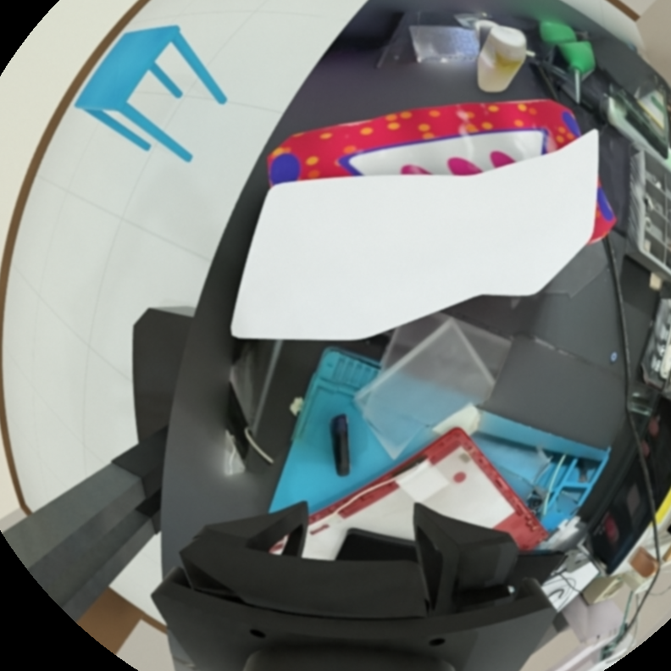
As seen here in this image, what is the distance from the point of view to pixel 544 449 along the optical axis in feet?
0.660

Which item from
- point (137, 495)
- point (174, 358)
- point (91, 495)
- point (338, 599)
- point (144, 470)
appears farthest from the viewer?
point (174, 358)

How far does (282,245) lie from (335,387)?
5.04 inches

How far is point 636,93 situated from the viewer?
0.434ft

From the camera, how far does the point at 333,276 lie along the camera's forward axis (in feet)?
0.349

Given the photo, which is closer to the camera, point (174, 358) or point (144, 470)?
point (144, 470)

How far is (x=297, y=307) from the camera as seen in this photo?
11.1 cm

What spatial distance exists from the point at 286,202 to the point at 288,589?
12.8 centimetres

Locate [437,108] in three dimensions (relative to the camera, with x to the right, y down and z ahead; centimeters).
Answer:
(4.9, -11.3, 11.3)

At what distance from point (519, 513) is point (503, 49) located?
1.310ft

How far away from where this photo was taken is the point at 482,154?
0.112 metres

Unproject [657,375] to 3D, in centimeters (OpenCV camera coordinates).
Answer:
(30.2, 5.2, 16.5)

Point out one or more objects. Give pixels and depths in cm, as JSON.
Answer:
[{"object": "red tissue box", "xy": [496, 216], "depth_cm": 9.7}, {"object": "clear plastic sheet", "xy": [416, 374], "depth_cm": 20.5}, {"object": "grey parts organizer box", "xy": [659, 251], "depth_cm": 14.5}, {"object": "small black bar", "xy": [337, 432], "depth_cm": 21.0}]

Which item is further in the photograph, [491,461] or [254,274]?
[491,461]

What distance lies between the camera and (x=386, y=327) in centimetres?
11.1

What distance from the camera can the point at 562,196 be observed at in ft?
0.299

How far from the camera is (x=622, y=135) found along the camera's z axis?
0.489 feet

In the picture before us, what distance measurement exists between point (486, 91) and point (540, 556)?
17.17 inches
